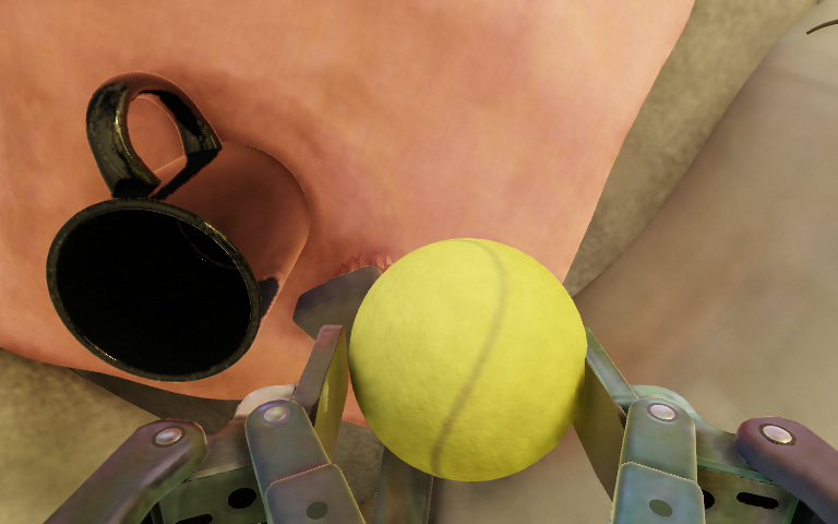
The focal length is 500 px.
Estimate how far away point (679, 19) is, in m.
0.272
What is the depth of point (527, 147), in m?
0.252
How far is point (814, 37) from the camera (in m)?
0.308
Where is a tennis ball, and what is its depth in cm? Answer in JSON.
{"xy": [437, 391], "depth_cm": 10.8}
